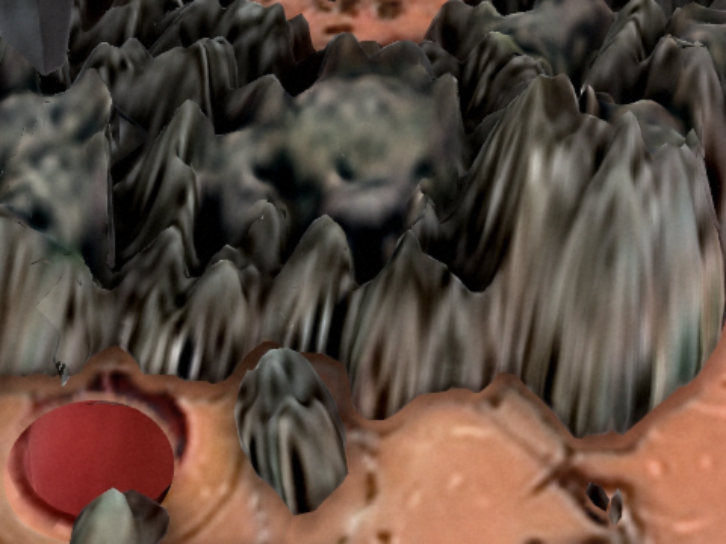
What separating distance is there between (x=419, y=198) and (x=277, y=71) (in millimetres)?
38

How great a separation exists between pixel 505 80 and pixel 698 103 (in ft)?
0.107

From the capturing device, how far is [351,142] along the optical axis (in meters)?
0.364

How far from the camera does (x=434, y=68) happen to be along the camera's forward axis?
37.9cm

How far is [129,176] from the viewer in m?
0.369

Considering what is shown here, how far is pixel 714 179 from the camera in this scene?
36.3 centimetres

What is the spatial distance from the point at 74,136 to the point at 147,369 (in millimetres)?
39

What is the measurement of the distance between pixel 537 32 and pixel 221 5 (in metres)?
0.055

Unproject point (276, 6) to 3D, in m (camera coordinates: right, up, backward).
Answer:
(-0.014, 0.044, -0.380)

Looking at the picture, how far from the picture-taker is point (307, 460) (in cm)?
34.0

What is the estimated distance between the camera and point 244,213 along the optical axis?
1.185 feet

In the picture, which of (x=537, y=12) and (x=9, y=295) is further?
(x=537, y=12)

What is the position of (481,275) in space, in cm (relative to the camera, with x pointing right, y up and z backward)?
(1.8, -0.1, -35.3)

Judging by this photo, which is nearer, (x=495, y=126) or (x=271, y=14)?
(x=495, y=126)

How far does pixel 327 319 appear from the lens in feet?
1.167

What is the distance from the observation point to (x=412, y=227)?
357 millimetres
